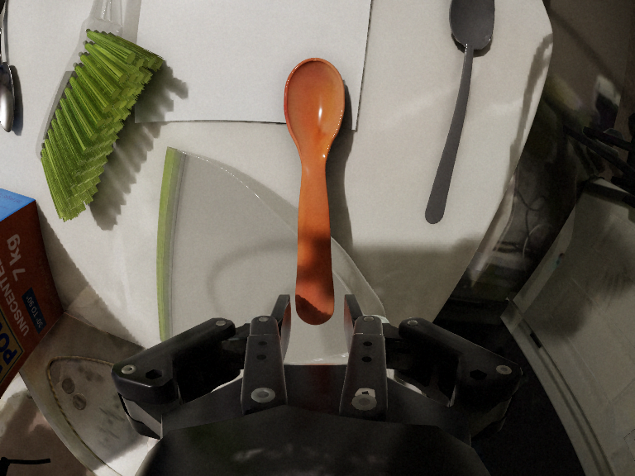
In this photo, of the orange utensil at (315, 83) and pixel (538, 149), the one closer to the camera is the orange utensil at (315, 83).
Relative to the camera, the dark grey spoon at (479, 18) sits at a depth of 120 millimeters.
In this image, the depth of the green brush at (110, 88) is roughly 113 millimeters.
